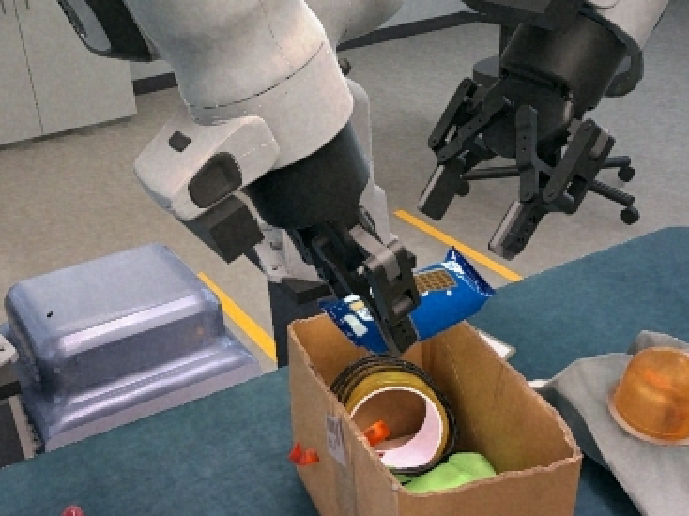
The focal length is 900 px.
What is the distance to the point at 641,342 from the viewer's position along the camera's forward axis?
0.871 m

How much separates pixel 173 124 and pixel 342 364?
331 mm

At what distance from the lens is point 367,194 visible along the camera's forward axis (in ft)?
3.590

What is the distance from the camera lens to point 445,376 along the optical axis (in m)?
0.775

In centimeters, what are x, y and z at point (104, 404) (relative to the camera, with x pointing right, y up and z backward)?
(-27.1, -16.5, -101.2)

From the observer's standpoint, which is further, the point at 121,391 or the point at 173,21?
the point at 121,391

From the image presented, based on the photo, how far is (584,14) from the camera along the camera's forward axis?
597 millimetres

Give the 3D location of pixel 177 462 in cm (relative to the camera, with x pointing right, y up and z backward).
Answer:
(-15.6, -19.1, -83.9)

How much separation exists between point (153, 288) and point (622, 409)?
0.572 metres

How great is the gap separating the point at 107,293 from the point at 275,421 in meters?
0.315

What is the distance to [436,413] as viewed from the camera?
750 millimetres

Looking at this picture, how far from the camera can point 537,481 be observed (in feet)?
1.884

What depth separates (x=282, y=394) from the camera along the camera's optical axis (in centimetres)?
92.6

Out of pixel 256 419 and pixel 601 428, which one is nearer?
pixel 601 428

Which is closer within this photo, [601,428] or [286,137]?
[286,137]

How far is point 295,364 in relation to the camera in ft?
2.412

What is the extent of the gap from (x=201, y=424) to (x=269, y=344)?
5.043 ft
